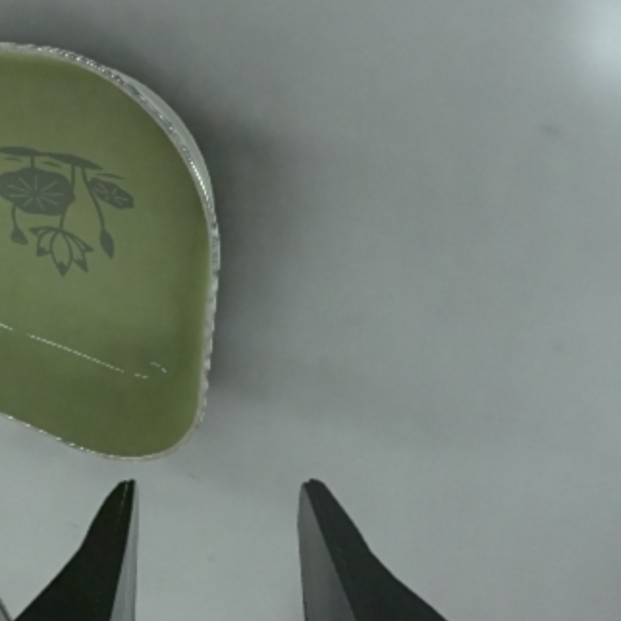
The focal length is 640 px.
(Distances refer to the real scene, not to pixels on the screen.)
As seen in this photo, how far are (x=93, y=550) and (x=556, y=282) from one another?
13.2 centimetres

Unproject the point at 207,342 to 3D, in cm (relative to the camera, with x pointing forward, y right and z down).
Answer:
(16.6, -2.7, 0.8)

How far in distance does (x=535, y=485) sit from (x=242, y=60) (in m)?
0.162

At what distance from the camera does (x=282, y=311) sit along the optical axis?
0.199m

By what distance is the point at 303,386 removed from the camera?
0.704 feet

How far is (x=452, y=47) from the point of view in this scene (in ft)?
0.462

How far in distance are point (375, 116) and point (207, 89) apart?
0.147 ft

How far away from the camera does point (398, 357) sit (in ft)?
0.643

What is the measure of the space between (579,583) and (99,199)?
22.8cm

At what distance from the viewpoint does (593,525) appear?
208mm

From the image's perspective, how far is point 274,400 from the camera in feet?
0.729

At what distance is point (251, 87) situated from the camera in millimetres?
161

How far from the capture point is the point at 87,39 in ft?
0.535

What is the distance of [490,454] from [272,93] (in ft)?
0.431

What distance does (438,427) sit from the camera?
206 mm

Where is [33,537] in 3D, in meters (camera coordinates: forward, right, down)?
(0.356, -0.171, 0.141)

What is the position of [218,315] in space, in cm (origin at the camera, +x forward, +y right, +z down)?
(20.8, -3.0, 0.2)
